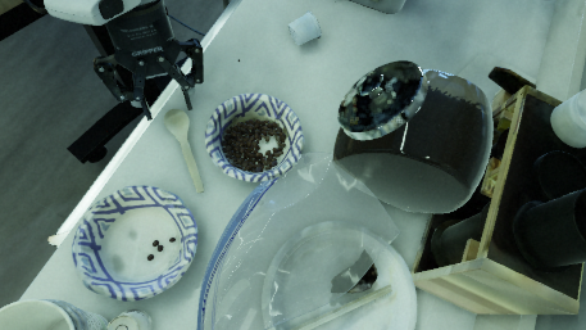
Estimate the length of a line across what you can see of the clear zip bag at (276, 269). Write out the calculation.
Physical size ≈ 17.3 cm
Edge pixels: (229, 222), (316, 309)
Apparent size = √((316 − 229)² + (309 − 222)²) = 123 px
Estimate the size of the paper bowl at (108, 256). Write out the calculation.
Physical size ≈ 15.2 cm
Edge pixels: (116, 299), (154, 186)
Apparent size = √((154 − 116)² + (299 − 186)²) = 119 px
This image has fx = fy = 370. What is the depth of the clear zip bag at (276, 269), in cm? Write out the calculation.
Distance from the camera = focal length × physical size / apparent size = 370 × 17.3 / 123 = 52.0 cm
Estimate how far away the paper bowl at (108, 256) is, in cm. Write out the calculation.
Distance from the camera = focal length × physical size / apparent size = 370 × 15.2 / 119 = 47.3 cm
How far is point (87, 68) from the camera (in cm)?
152.5
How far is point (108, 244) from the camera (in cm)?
52.2
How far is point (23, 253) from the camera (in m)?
1.257
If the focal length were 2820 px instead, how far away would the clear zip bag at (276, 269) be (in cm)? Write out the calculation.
Distance from the camera = focal length × physical size / apparent size = 2820 × 17.3 / 123 = 396.6 cm
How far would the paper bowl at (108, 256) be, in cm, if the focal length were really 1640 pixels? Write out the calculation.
Distance from the camera = focal length × physical size / apparent size = 1640 × 15.2 / 119 = 209.5 cm
